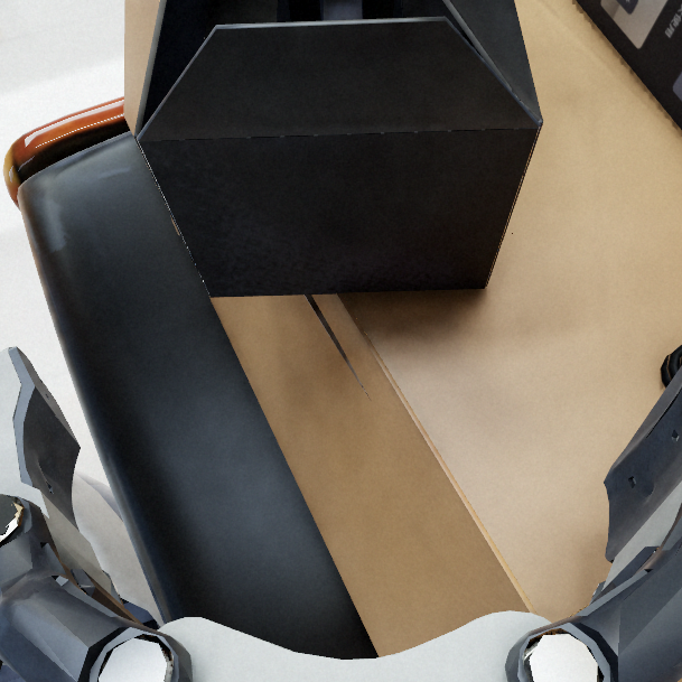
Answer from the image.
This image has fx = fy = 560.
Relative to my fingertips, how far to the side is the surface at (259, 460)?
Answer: 4.4 cm to the left
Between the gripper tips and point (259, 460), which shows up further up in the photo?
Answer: the gripper tips
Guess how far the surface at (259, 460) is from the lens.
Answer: roughly 26.9 cm
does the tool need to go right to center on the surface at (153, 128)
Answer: nope
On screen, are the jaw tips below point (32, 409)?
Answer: nope
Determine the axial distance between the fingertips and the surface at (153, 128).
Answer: roughly 2.9 cm
